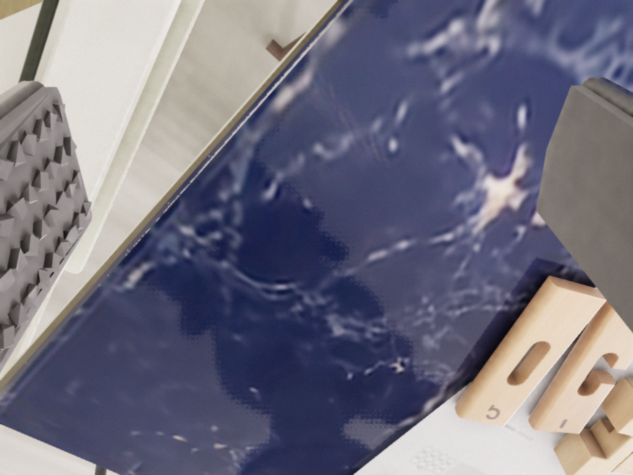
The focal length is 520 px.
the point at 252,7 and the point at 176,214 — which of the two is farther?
the point at 252,7

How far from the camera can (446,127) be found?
194mm

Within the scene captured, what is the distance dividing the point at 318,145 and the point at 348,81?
0.03m

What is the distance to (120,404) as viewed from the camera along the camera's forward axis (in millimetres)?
266

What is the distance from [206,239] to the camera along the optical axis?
8.46 inches

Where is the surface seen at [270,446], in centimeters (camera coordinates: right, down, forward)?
(-2.6, 11.7, 29.2)

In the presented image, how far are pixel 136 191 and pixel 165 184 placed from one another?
63 millimetres

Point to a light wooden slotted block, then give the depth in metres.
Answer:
(492, 396), 0.262 metres

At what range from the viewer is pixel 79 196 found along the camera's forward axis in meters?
0.09

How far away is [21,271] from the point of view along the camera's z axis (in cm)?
7.0

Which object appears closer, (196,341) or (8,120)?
(8,120)

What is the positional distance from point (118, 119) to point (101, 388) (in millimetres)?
150

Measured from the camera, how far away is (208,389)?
0.26 metres

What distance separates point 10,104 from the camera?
0.07 meters

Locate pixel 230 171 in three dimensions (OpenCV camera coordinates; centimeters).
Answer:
(-3.3, -2.5, 19.9)

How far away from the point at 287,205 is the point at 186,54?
78.8cm

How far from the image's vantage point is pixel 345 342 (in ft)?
0.83

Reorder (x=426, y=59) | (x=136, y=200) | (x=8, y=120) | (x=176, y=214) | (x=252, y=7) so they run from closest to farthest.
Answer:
(x=8, y=120)
(x=426, y=59)
(x=176, y=214)
(x=252, y=7)
(x=136, y=200)
